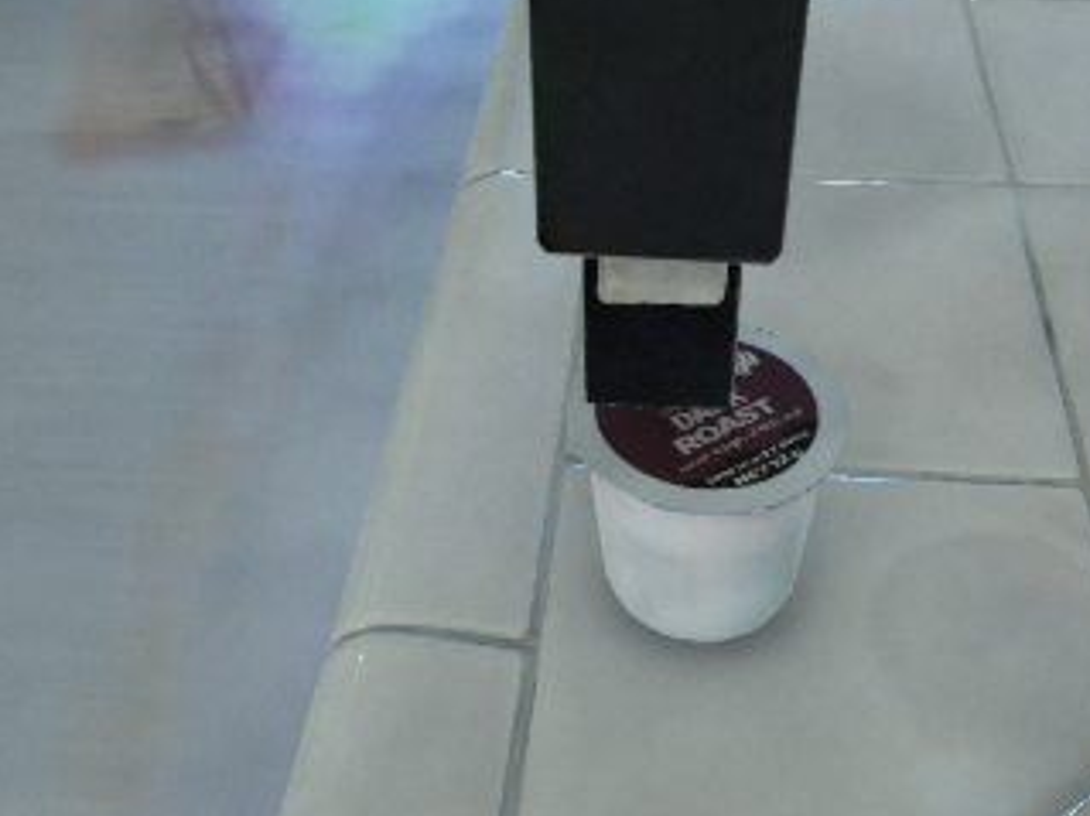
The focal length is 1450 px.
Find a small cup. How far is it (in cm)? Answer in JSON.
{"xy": [719, 558], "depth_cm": 25.5}
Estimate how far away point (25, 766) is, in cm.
130.8
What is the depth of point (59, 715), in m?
1.35
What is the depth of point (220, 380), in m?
1.72
